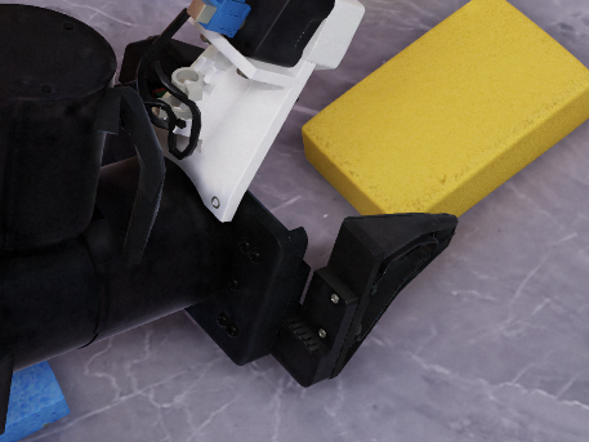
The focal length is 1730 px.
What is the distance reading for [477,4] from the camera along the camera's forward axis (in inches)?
29.83

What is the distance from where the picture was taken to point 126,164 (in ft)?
2.052

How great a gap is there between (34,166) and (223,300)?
12.7 centimetres

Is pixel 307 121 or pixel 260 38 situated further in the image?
pixel 307 121

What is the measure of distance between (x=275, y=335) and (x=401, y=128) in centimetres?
12.8

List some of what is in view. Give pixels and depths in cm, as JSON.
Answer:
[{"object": "yellow cleaning sponge", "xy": [424, 97], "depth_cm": 73.3}]

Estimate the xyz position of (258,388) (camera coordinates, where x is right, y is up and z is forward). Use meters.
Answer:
(-0.015, -0.068, 0.698)

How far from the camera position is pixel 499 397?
0.686 meters

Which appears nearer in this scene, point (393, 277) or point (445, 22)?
point (393, 277)

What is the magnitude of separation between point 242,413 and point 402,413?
6.4 cm

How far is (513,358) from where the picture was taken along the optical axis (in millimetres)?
694

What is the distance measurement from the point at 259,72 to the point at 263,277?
7.8 centimetres

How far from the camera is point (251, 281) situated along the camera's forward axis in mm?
624

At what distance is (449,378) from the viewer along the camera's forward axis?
0.692 metres

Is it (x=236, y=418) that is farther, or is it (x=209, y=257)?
(x=236, y=418)

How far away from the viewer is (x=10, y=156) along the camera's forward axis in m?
0.532

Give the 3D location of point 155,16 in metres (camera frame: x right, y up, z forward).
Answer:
(-0.065, 0.096, 0.805)

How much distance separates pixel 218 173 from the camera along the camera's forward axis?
0.614 metres
